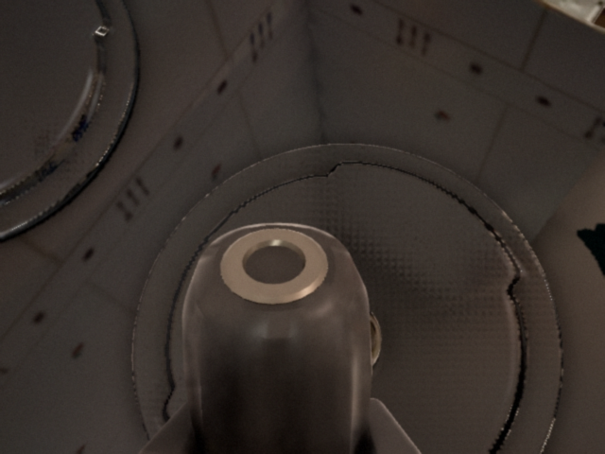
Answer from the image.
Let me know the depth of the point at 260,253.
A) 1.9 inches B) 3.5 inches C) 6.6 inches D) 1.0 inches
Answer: B
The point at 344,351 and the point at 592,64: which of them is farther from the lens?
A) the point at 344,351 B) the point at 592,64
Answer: B
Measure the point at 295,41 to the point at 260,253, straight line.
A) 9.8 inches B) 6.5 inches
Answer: A
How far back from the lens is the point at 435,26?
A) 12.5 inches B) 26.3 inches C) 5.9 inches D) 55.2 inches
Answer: A
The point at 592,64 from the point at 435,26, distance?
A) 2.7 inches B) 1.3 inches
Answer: A
